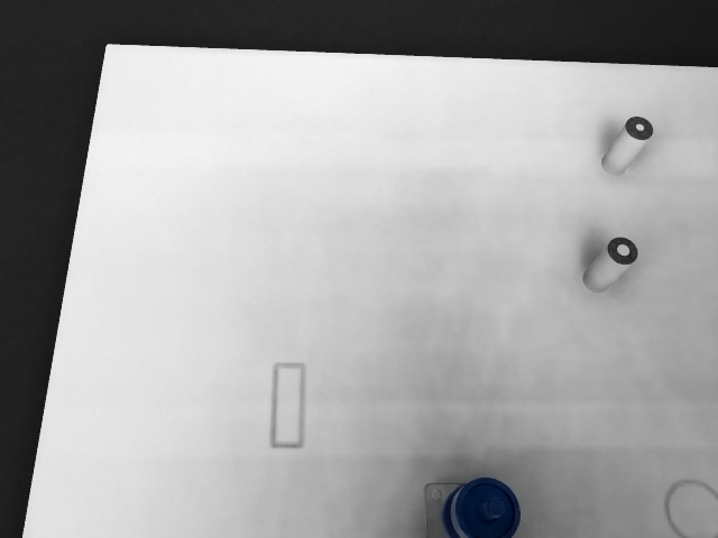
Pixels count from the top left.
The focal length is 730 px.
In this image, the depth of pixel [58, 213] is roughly 21 cm.
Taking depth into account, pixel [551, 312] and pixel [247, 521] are 10 cm apart.
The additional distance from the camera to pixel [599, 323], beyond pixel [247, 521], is 3 cm.
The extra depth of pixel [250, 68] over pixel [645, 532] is 5 cm.
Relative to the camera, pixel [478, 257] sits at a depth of 20 cm.
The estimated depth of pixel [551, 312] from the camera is 20 cm.
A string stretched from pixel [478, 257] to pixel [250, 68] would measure 9 cm.
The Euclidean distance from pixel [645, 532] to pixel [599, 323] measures 5 cm.
